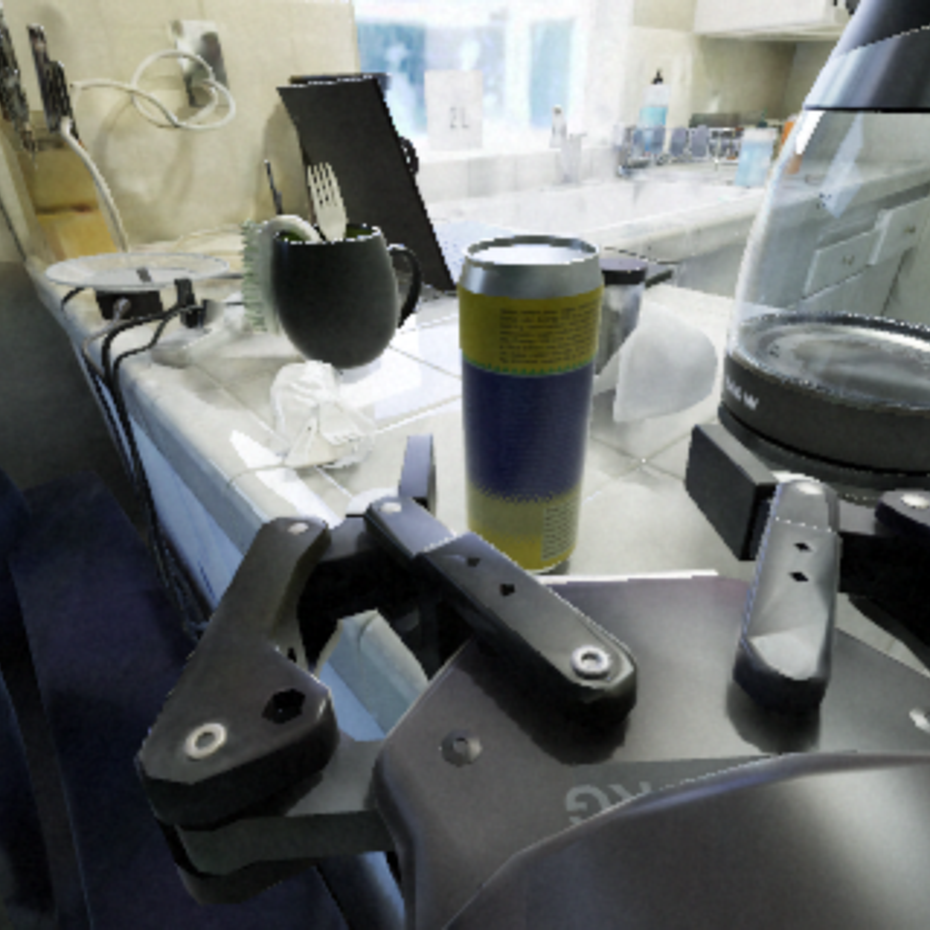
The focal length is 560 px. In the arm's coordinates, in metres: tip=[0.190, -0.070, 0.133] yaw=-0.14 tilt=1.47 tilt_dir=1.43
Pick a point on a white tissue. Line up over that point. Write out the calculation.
White tissue: pixel (655, 379)
Where the gripper would land: (542, 670)
Error right in the picture ≈ 0.088 m
Error up in the picture ≈ 0.164 m
Picture right, in the arm's axes = (cos(yaw), sin(yaw)) = (cos(-0.14), sin(-0.14)) = (0.990, -0.140)
Picture up, in the arm's axes = (-sin(yaw), cos(yaw)) = (0.140, 0.990)
Move = error right × picture right + error up × picture up = 0.088 × (0.990, -0.140) + 0.164 × (0.140, 0.990) = (0.110, 0.150) m
Goal = tip + move = (0.190, -0.070) + (0.110, 0.150) = (0.300, 0.080) m
Length of the move = √(0.110² + 0.150²) = 0.186 m
Lined up already (within 0.02 m)? 0.186 ≥ 0.02, so no
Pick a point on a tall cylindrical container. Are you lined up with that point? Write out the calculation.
Tall cylindrical container: pixel (536, 358)
Where the gripper would land: (542, 670)
Error right in the picture ≈ -0.001 m
Error up in the picture ≈ 0.049 m
Picture right, in the arm's axes = (cos(yaw), sin(yaw)) = (cos(-0.14), sin(-0.14)) = (0.990, -0.140)
Picture up, in the arm's axes = (-sin(yaw), cos(yaw)) = (0.140, 0.990)
Move = error right × picture right + error up × picture up = -0.001 × (0.990, -0.140) + 0.049 × (0.140, 0.990) = (0.006, 0.049) m
Goal = tip + move = (0.190, -0.070) + (0.006, 0.049) = (0.196, -0.021) m
Length of the move = √(0.006² + 0.049²) = 0.049 m
Lined up (within 0.02 m)? 0.049 ≥ 0.02, so no
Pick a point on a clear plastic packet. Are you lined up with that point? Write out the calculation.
Clear plastic packet: pixel (321, 405)
Where the gripper would land: (542, 670)
Error right in the picture ≈ -0.130 m
Error up in the picture ≈ 0.218 m
Picture right, in the arm's axes = (cos(yaw), sin(yaw)) = (cos(-0.14), sin(-0.14)) = (0.990, -0.140)
Picture up, in the arm's axes = (-sin(yaw), cos(yaw)) = (0.140, 0.990)
Move = error right × picture right + error up × picture up = -0.130 × (0.990, -0.140) + 0.218 × (0.140, 0.990) = (-0.098, 0.234) m
Goal = tip + move = (0.190, -0.070) + (-0.098, 0.234) = (0.092, 0.164) m
Length of the move = √((-0.098)² + 0.234²) = 0.254 m
Lined up (within 0.02 m)? 0.254 ≥ 0.02, so no
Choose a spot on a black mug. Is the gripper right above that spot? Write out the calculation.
Black mug: pixel (356, 280)
Where the gripper would land: (542, 670)
Error right in the picture ≈ -0.108 m
Error up in the picture ≈ 0.302 m
Picture right, in the arm's axes = (cos(yaw), sin(yaw)) = (cos(-0.14), sin(-0.14)) = (0.990, -0.140)
Picture up, in the arm's axes = (-sin(yaw), cos(yaw)) = (0.140, 0.990)
Move = error right × picture right + error up × picture up = -0.108 × (0.990, -0.140) + 0.302 × (0.140, 0.990) = (-0.065, 0.314) m
Goal = tip + move = (0.190, -0.070) + (-0.065, 0.314) = (0.125, 0.244) m
Length of the move = √((-0.065)² + 0.314²) = 0.321 m
Lined up (within 0.02 m)? 0.321 ≥ 0.02, so no
